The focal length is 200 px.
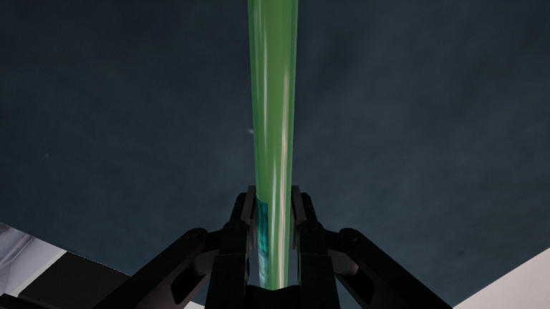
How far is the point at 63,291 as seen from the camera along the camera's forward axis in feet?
0.928

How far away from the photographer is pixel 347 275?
0.097 m

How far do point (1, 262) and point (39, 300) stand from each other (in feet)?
0.677

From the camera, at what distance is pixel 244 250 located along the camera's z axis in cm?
8.8

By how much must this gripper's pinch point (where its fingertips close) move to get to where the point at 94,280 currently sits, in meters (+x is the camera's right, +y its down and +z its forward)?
(-0.278, 0.162, 0.172)

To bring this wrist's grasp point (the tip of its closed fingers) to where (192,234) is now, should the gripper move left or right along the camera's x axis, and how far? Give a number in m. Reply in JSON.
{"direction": "left", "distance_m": 0.038}

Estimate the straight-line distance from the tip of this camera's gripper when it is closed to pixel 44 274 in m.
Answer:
0.381

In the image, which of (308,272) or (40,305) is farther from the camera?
(40,305)

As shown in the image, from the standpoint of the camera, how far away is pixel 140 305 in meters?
0.069

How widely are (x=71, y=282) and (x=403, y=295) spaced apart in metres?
0.432

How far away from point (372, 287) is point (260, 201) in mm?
69

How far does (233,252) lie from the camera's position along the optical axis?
0.286 feet

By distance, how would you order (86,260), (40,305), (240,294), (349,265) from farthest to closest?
1. (86,260)
2. (40,305)
3. (349,265)
4. (240,294)

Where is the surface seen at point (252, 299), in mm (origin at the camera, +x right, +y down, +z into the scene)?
(-8, 51, 70)

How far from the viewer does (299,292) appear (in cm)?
7.3

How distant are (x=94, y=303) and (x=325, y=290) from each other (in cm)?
39.8

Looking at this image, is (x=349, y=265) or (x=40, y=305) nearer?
(x=349, y=265)

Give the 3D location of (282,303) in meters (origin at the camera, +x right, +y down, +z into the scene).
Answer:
(0.003, 0.051, 0.069)

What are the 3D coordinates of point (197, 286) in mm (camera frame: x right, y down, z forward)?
(-36, 62, 94)

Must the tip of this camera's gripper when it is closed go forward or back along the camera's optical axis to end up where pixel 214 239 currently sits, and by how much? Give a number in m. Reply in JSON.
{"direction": "back", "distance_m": 0.040}

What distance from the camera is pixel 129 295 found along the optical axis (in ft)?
0.231

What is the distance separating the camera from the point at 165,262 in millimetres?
83

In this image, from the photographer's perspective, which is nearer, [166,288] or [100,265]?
[166,288]

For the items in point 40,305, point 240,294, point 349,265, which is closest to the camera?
point 240,294

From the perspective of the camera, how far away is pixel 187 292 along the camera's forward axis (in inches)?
3.55
